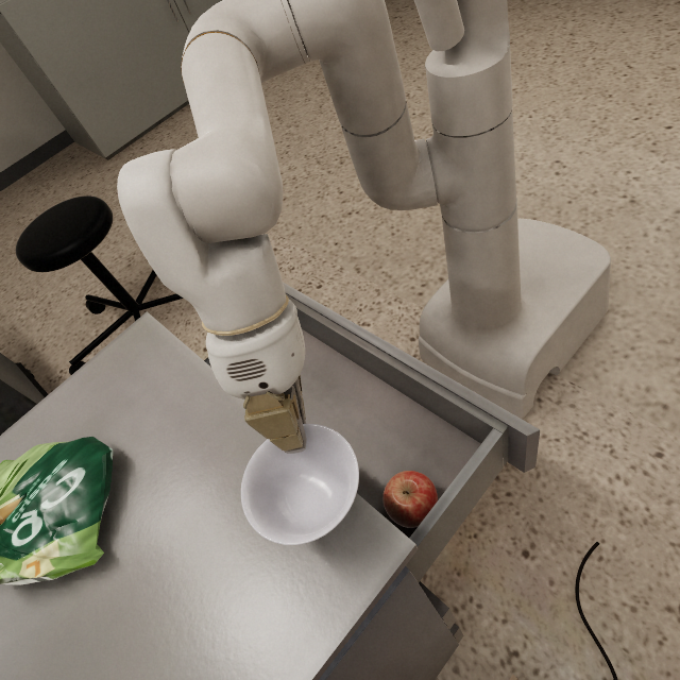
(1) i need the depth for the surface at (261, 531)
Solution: 46.0 cm.
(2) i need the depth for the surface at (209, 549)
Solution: 55.7 cm.
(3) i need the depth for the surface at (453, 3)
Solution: 68.2 cm.
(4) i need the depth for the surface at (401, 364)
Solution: 81.0 cm.
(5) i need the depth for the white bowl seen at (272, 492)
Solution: 52.0 cm.
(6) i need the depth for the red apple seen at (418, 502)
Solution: 68.2 cm.
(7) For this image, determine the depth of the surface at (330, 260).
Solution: 198.4 cm.
